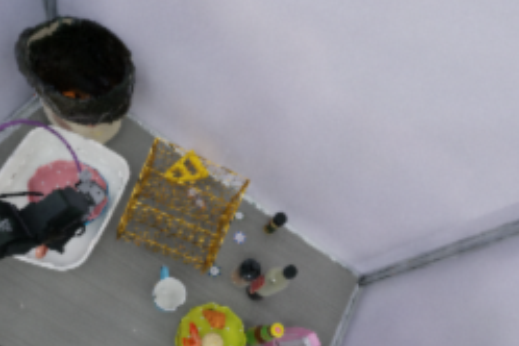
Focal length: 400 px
object width the trash bin near <76, 53> ... 0.252 m
